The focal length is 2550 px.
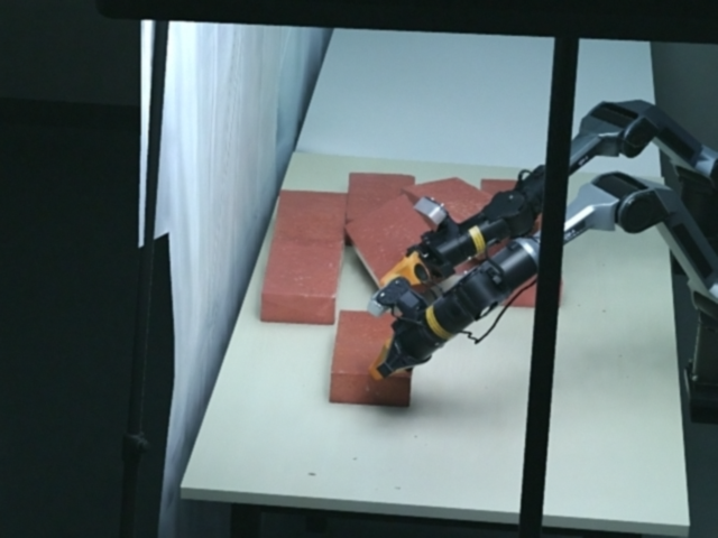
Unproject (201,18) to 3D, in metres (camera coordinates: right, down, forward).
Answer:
(-0.157, -0.250, 2.538)

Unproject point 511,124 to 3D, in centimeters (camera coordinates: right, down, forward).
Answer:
(29.9, -28.3, 500.4)

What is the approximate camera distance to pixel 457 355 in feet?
12.96

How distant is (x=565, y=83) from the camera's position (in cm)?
265.3

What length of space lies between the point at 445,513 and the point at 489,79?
1943 millimetres

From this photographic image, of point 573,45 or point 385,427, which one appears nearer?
point 573,45

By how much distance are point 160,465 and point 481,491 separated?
5.907ft

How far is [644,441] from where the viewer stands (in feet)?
12.12

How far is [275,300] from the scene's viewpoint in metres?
4.03

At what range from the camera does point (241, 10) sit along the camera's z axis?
2.52 m

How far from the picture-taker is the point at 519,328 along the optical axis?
406.0cm

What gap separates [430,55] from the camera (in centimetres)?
541.1

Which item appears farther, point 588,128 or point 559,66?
point 588,128

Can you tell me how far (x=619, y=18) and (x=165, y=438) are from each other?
297.0 cm

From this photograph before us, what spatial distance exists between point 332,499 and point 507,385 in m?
0.48

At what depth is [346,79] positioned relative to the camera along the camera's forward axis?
17.173 feet

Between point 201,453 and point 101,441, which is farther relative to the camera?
point 101,441
